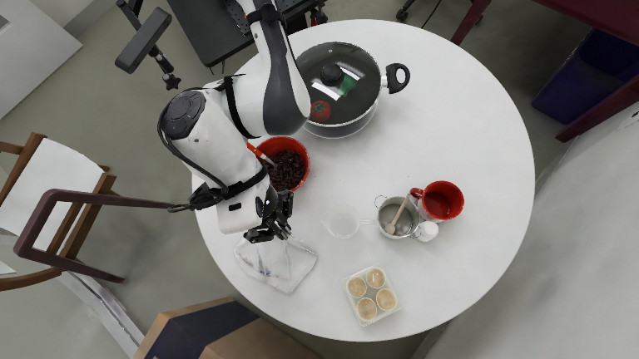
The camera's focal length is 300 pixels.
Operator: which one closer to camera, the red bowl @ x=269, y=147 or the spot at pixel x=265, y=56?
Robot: spot at pixel x=265, y=56
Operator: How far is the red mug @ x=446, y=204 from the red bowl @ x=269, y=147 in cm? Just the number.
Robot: 47.6
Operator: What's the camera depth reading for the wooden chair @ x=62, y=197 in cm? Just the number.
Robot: 104.2
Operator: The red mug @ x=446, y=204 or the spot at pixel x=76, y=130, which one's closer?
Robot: red mug @ x=446, y=204
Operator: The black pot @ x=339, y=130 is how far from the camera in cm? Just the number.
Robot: 74.2
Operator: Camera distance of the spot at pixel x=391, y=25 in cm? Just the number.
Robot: 91.4
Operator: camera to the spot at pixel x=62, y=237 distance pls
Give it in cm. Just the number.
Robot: 111.4
